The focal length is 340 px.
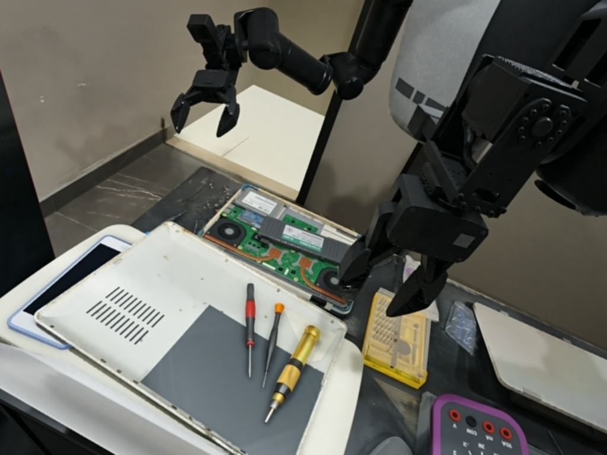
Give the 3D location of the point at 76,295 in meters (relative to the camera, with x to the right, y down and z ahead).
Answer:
(-0.274, 0.082, 0.408)

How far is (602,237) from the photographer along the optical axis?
159.9 centimetres

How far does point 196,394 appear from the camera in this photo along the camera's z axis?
37.0 centimetres

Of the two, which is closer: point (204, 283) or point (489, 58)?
point (489, 58)

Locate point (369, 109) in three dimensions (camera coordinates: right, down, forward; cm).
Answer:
(31.9, -56.8, 163.4)

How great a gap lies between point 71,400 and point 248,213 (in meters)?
0.549

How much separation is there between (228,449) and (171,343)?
13.5 cm

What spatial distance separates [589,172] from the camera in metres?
0.249

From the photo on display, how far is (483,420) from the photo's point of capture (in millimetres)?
497

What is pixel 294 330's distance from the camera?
472mm

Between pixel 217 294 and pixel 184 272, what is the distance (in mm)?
60

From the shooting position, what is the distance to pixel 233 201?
76.2 centimetres

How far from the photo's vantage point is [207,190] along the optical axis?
2.633ft

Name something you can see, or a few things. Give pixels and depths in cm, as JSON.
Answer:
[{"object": "clear zip bag", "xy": [465, 337], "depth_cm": 68.9}, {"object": "dark grey laptop battery", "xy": [291, 236], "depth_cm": 71.8}, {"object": "closed white laptop", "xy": [574, 390], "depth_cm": 61.1}, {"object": "gold screwdriver handle", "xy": [307, 337], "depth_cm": 44.5}, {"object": "orange capped black screwdriver", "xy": [272, 346], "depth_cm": 43.0}]

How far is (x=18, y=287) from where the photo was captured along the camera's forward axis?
0.405m

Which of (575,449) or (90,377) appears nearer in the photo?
(90,377)

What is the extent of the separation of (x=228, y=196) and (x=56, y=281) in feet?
1.419

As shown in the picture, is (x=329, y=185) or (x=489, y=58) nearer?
(x=489, y=58)
